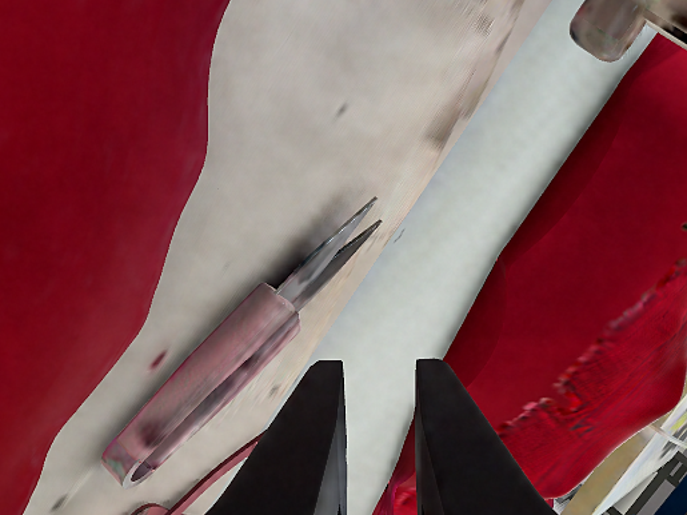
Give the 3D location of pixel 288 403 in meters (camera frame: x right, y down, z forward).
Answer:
(-0.005, 0.013, 0.099)

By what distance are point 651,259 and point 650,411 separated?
7.9 cm

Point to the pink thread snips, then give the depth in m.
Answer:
[250, 332], 0.292 m

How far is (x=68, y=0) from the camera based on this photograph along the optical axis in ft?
0.51

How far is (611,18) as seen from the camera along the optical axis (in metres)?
0.20

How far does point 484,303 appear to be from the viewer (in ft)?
1.50

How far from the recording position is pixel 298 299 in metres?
0.31

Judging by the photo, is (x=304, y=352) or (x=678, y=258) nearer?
(x=304, y=352)

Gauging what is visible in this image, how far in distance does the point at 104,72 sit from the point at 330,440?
96mm

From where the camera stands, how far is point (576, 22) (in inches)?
8.17

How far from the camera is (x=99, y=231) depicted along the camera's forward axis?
185 mm

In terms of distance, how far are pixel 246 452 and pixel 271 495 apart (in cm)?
29.4

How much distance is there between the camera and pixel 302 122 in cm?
26.1

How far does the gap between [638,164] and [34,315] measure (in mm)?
297

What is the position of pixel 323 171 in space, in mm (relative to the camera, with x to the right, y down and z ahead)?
(-5, -23, 286)

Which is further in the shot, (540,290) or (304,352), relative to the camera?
(540,290)

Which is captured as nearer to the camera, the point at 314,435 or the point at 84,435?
the point at 314,435

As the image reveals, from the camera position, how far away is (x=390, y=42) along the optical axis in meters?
0.27
